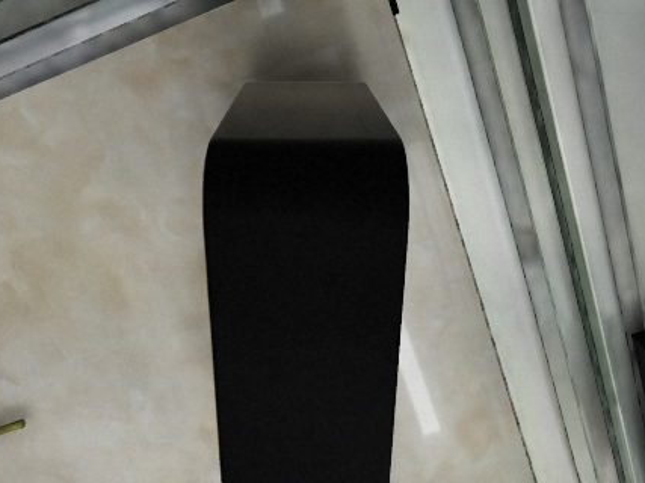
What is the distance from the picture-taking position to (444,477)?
288mm

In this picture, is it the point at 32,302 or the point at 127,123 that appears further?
the point at 32,302

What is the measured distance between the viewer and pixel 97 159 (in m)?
0.222

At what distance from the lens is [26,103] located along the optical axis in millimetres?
213

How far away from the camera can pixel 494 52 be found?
22.8cm

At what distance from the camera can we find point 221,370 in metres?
0.131

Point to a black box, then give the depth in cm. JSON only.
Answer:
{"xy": [271, 174], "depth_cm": 11.8}

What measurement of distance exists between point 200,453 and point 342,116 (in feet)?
0.639

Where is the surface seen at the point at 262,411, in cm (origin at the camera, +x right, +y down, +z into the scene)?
(-1.4, 3.8, 13.5)

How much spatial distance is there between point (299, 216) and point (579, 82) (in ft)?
0.504

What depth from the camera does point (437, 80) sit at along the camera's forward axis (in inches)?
9.13

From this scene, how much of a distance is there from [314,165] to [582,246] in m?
0.164

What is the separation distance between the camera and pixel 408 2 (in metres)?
0.220

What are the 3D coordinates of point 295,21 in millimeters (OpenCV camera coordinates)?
(-9, -75, 205)

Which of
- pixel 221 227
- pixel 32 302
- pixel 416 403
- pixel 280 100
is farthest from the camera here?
pixel 416 403

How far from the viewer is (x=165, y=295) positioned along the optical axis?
0.245 metres

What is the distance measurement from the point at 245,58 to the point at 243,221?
11.1 cm

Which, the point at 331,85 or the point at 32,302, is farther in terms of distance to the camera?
the point at 32,302
